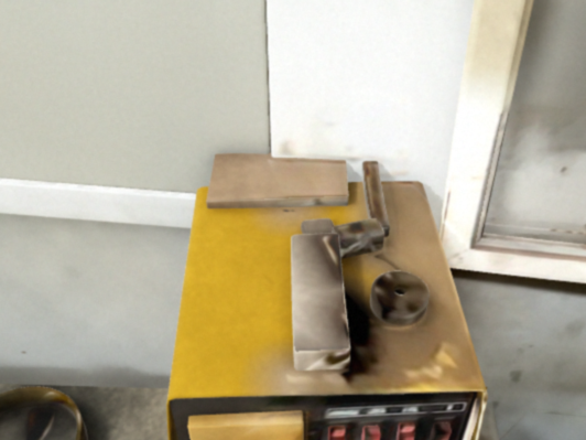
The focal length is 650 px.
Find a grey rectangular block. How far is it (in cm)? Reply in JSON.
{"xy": [322, 321], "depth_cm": 40.6}
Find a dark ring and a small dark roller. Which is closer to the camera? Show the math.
Dark ring: pixel (60, 401), depth ≈ 67.6 cm
Small dark roller: pixel (388, 292), depth ≈ 43.1 cm
Compare the depths: 43.1 < 67.6
Answer: small dark roller
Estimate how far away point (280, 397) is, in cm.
39.7
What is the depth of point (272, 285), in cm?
45.7
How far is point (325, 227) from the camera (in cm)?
49.3
